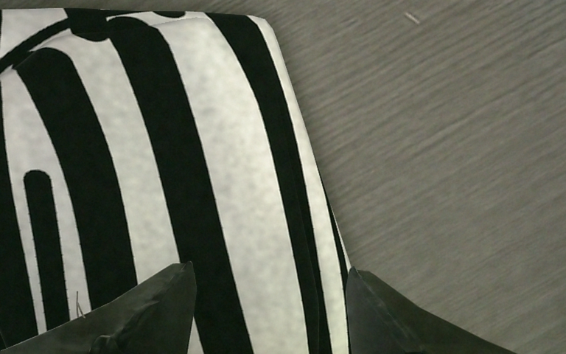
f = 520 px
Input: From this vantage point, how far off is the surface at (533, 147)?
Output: 22.6 centimeters
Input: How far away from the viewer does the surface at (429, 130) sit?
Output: 22.6 centimeters
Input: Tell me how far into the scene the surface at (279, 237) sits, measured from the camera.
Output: 20.0 centimeters
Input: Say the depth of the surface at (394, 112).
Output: 22.5 centimeters
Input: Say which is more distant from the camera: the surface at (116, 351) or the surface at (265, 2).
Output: The surface at (265, 2)
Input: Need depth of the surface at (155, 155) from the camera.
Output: 19.6 centimeters
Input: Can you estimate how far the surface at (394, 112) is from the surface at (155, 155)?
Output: 10.3 centimeters
